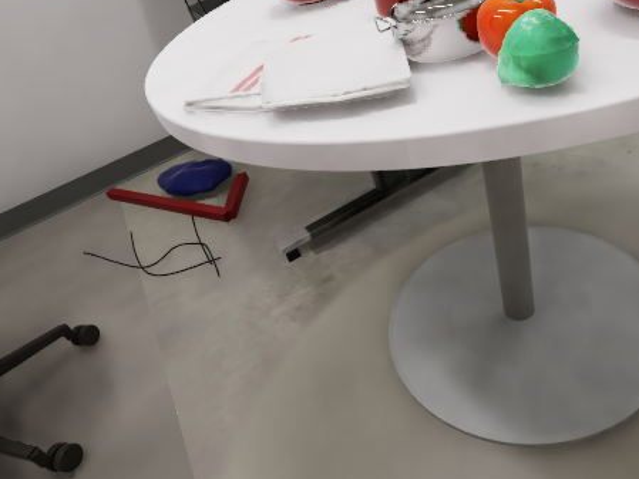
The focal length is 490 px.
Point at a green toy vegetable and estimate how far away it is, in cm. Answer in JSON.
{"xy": [532, 50], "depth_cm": 31.0}
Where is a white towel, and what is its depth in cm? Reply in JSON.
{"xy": [261, 68], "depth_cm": 49.0}
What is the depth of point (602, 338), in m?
0.988
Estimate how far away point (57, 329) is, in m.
1.328
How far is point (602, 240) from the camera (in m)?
1.200
